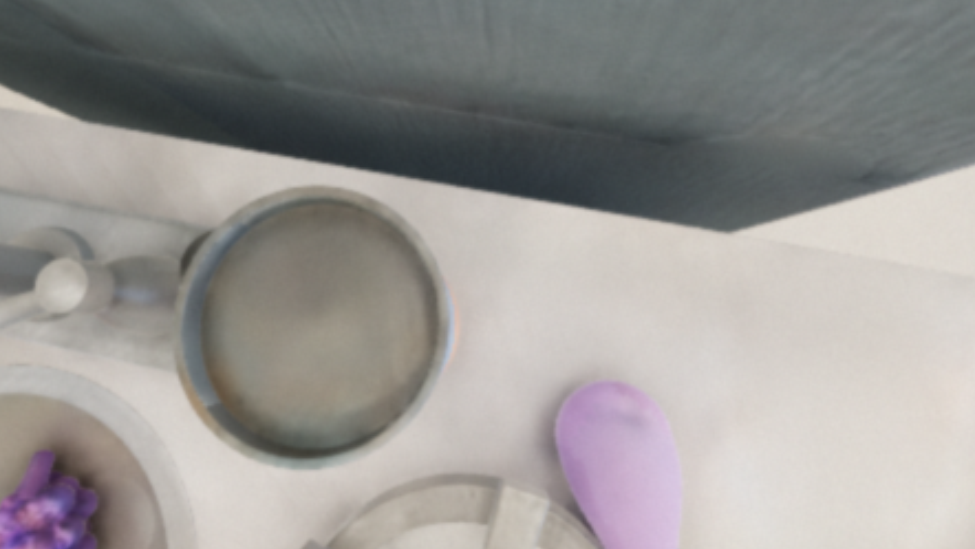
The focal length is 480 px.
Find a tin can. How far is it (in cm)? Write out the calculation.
Position in the image: (373, 320)
Endpoints: (192, 406), (428, 249)
Size in pixels = √((428 − 192)² + (406 − 249)²) = 283 px
True size ≈ 6.5 cm
Distance from the camera = focal length × true size ÷ size in pixels = 480 × 6.5 ÷ 283 = 11.0 cm
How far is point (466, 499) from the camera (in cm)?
17.1
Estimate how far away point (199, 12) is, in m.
0.21
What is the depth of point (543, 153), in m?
0.31
